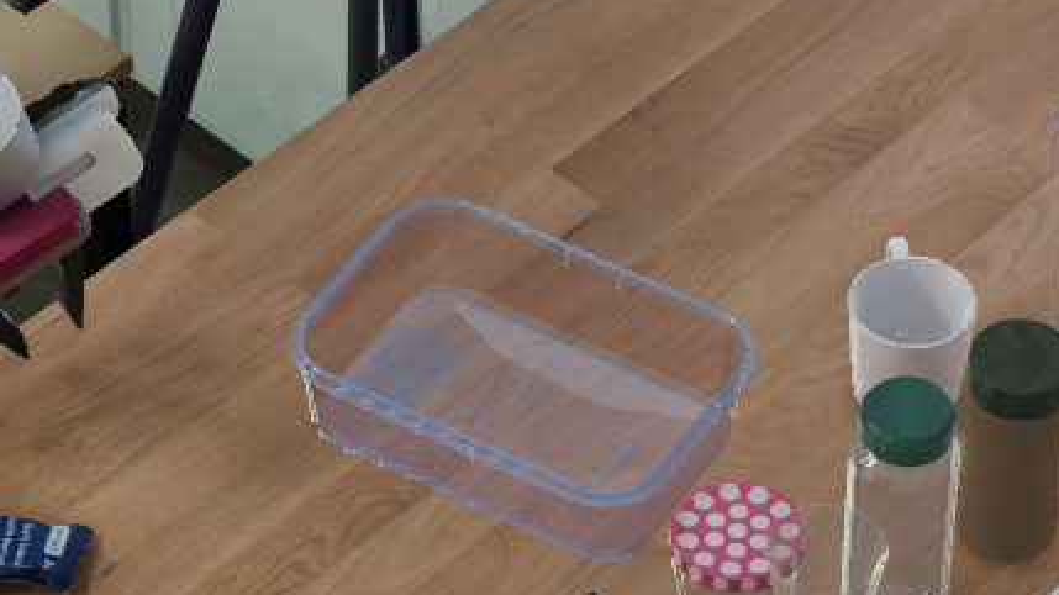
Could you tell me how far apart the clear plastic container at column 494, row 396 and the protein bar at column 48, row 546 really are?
about 0.3 m
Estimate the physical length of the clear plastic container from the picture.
about 0.3 m
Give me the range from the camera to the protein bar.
about 3.4 m
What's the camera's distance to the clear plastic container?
about 3.5 m
